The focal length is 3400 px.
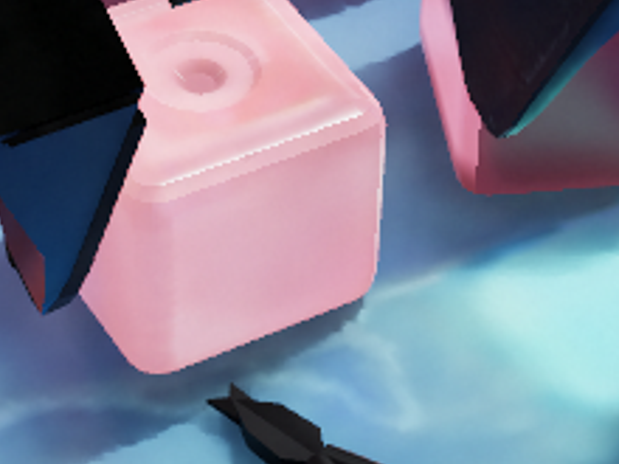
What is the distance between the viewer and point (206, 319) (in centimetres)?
68.0

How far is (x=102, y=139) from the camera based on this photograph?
0.450 m

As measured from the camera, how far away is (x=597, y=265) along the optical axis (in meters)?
0.717

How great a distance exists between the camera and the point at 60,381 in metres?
0.689

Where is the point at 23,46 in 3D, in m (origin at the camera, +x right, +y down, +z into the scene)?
(-0.037, -0.024, 0.437)

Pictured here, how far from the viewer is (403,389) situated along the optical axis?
69.0 cm

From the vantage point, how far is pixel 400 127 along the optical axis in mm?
747

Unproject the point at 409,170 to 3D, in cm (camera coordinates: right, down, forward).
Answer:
(2.2, -1.3, 73.7)

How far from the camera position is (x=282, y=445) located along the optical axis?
669 millimetres

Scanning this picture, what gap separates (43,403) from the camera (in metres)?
0.685
